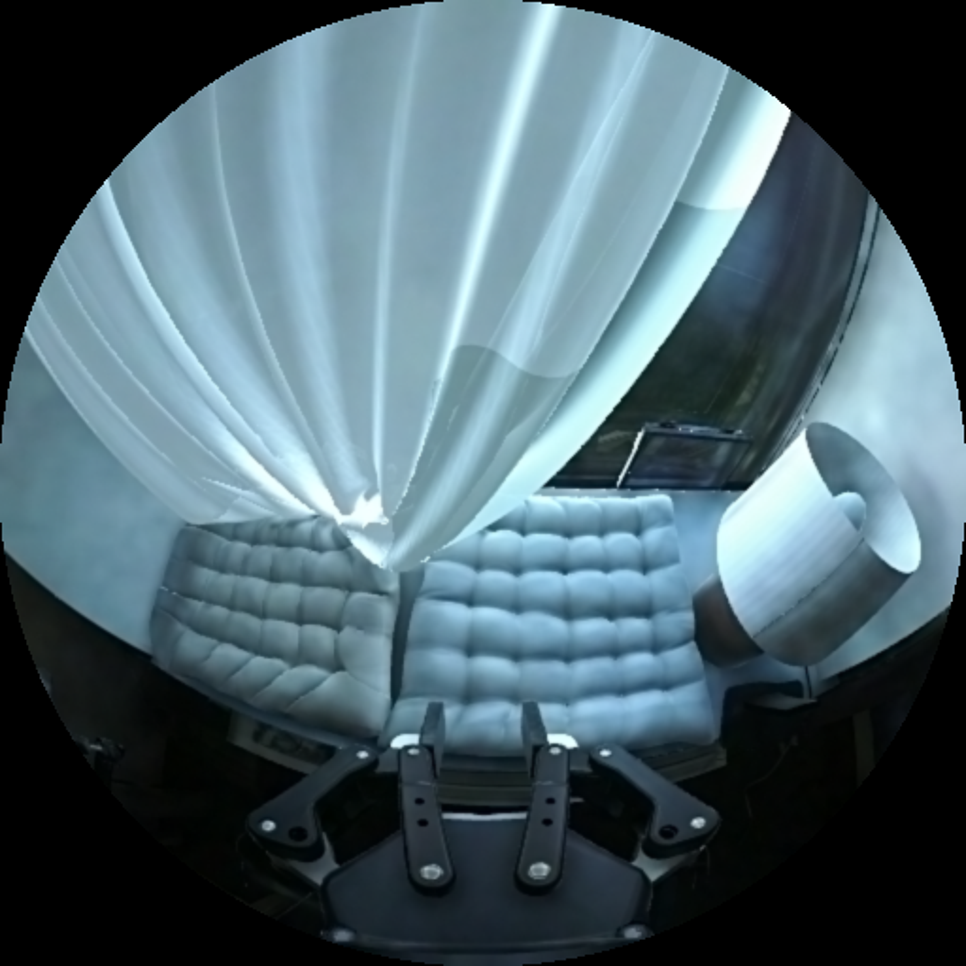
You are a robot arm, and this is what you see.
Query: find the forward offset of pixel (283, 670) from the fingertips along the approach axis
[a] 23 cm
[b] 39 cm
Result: [a]
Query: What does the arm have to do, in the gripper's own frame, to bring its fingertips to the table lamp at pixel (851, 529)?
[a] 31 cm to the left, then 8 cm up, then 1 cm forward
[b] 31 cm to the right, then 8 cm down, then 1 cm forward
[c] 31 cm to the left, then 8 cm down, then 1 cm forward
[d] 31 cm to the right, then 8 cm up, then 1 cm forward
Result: [d]
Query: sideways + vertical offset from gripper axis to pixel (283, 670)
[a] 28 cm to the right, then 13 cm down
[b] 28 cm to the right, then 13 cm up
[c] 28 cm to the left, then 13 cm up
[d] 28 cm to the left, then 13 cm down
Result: [d]
